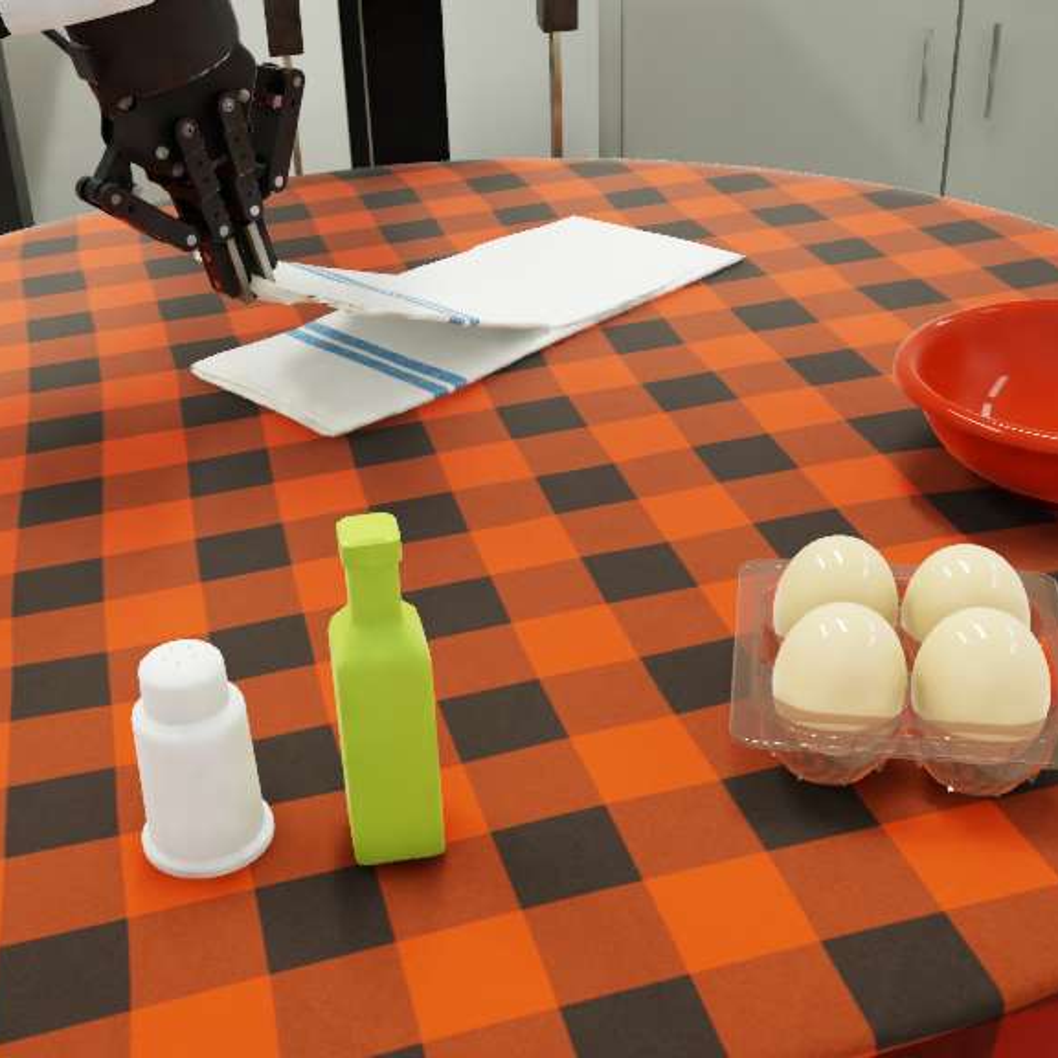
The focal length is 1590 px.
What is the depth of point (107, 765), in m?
0.576
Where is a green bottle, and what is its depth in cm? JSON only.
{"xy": [386, 744], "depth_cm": 49.3}
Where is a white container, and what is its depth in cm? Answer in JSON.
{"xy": [202, 788], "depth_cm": 50.4}
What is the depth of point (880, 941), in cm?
47.1
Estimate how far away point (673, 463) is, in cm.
75.3
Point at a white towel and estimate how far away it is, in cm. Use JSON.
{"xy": [386, 329], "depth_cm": 91.8}
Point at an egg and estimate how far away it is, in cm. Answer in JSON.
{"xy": [832, 652], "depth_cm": 51.2}
